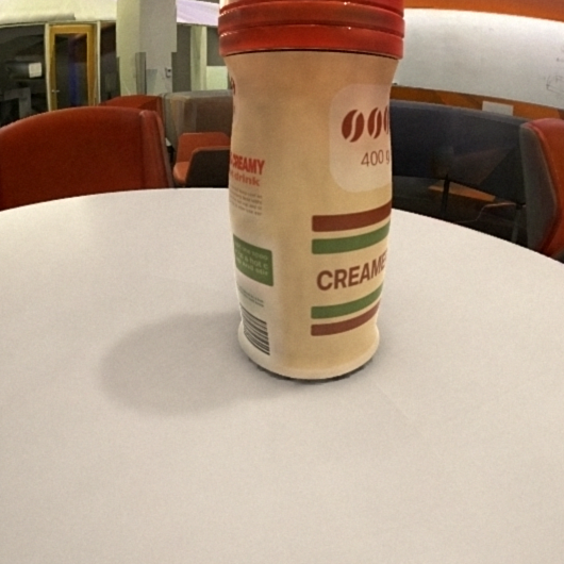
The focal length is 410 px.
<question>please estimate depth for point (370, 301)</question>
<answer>About 6.9 inches</answer>
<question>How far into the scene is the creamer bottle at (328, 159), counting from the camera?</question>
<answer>About 5.4 inches</answer>
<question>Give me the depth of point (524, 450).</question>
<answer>About 5.4 inches</answer>
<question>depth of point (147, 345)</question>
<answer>About 8.3 inches</answer>
